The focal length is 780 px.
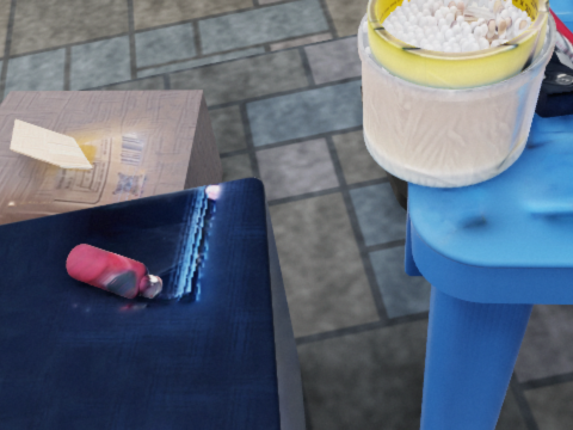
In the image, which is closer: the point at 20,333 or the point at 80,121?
the point at 20,333

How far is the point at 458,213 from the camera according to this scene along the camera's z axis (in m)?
0.413

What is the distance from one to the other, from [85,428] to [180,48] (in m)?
0.961

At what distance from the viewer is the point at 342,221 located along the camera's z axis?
3.544 feet

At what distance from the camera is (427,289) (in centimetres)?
98.7

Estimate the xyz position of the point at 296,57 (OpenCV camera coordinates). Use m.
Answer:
(0.017, -0.269, 1.343)

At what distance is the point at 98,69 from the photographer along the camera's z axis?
1.390 meters

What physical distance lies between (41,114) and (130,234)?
467 millimetres

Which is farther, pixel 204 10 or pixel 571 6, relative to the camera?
pixel 204 10

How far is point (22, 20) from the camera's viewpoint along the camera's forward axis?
153.2 cm

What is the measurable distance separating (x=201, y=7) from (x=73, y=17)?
25.4 cm

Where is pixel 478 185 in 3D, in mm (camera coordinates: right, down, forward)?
(103, -16, 424)

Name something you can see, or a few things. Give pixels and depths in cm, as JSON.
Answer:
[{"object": "yellow tape roll", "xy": [421, 61], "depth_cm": 36.7}, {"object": "pink-red cylinder", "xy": [115, 269], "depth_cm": 61.4}]

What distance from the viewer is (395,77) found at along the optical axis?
387 millimetres

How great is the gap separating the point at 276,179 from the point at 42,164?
334 millimetres

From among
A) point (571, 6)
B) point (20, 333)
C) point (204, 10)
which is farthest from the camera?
point (204, 10)

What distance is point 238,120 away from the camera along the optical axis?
125.1 cm

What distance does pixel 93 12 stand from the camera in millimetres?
1520
